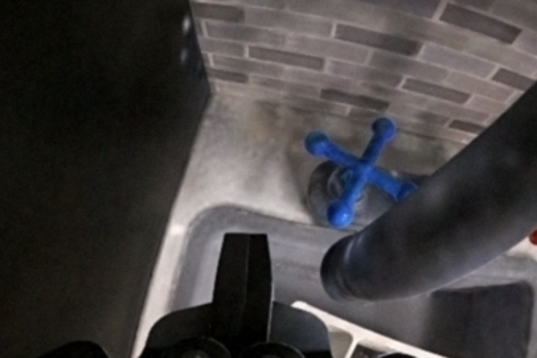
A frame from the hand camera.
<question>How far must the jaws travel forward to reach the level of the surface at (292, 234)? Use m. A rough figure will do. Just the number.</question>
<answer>0.09</answer>
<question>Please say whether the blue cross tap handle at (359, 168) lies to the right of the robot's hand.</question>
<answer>Yes.</answer>
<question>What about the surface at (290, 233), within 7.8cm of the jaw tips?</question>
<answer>No.</answer>
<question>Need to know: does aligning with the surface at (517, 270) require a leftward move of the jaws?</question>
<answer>No.</answer>
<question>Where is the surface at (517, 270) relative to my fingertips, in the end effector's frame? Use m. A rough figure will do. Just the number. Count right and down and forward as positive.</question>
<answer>(0.18, 0.08, 0.06)</answer>
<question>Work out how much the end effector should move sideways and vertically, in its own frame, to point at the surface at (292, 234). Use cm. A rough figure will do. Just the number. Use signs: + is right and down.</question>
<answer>(2, 5)</answer>
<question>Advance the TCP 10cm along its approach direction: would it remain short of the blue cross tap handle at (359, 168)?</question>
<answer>No.</answer>
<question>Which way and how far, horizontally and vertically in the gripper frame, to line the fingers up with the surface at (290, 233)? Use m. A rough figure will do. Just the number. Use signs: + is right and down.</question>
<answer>(0.02, 0.05)</answer>
